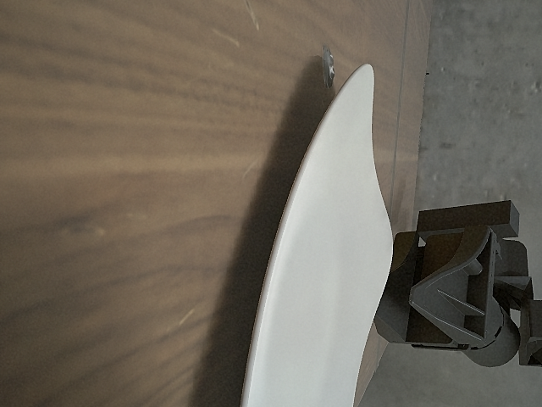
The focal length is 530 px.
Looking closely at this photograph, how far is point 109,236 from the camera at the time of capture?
0.119 meters

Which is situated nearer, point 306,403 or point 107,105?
point 107,105

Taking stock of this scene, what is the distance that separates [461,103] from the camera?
712 millimetres

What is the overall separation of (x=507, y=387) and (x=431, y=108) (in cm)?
39.3

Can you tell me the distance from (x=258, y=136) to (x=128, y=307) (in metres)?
0.088

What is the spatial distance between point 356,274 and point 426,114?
1.469 feet

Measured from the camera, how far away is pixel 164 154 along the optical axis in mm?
137

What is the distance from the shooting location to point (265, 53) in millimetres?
193

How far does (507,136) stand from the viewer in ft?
2.278

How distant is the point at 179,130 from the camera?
143 millimetres

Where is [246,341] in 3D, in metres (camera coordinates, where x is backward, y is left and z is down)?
(-0.203, 0.010, 0.053)

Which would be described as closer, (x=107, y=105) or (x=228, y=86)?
(x=107, y=105)

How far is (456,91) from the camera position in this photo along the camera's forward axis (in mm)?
712

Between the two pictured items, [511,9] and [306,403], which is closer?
[306,403]

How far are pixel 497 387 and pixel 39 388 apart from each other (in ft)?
2.438

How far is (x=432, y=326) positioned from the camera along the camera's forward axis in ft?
1.428

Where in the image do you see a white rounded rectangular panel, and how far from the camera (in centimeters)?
[333,235], 30.0 centimeters

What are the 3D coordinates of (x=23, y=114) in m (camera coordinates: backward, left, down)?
(-0.094, 0.044, -0.016)
